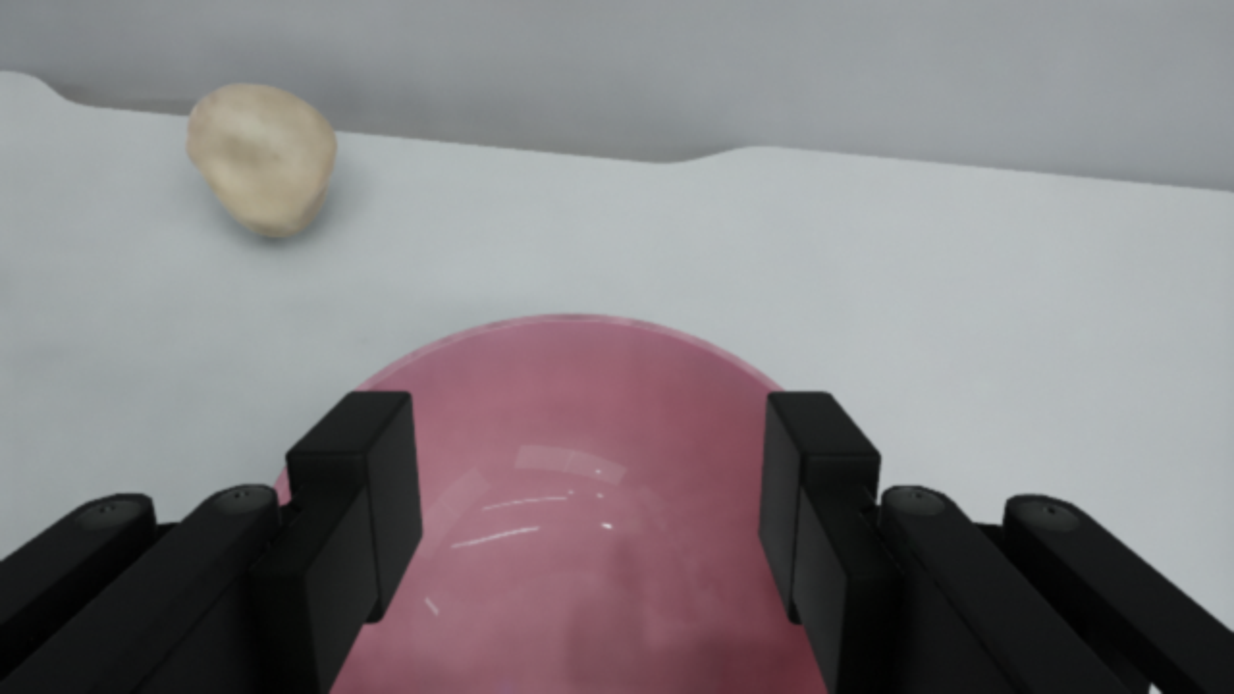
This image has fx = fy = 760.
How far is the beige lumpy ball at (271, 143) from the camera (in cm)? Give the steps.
Real span ~ 5.5 cm
Opposite edges: (217, 198), (310, 106)
Span in the image = sqrt((310 - 217)**2 + (198 - 106)**2) = 131 px
Distance from the camera = focal length * real span / span in the image = 760 * 5.5 / 131 = 31.9 cm
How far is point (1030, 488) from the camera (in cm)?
27.5
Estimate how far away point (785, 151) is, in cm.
40.0
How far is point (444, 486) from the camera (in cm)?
23.7
